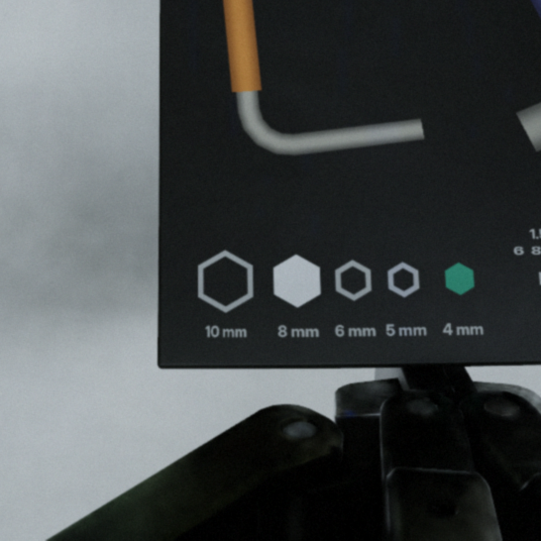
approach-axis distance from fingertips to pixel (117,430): 12 cm.
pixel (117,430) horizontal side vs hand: Left.
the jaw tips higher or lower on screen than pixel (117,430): Higher.
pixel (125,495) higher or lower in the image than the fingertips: Lower.
